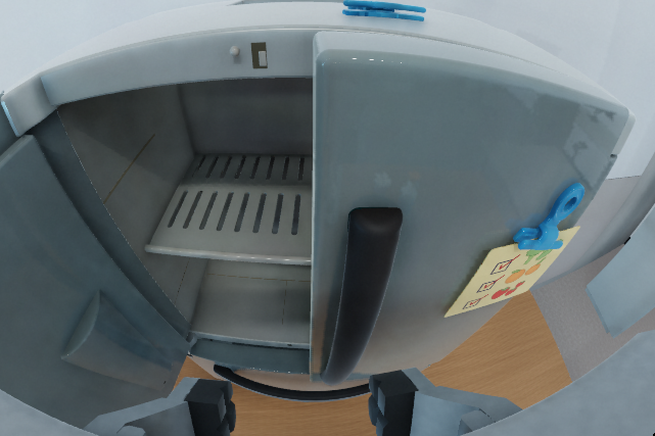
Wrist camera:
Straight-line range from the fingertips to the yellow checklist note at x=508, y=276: 14.7 centimetres.
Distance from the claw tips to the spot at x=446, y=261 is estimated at 9.6 centimetres.
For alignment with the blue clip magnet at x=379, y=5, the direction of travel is right.
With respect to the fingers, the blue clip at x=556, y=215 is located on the right.
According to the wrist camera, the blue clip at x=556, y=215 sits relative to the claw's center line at 5.8 centimetres up.
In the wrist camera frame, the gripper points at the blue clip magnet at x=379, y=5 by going up.
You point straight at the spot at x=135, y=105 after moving 15.1 centimetres to the left and 16.9 centimetres up.
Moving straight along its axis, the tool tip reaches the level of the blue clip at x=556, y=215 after 2.3 centimetres.
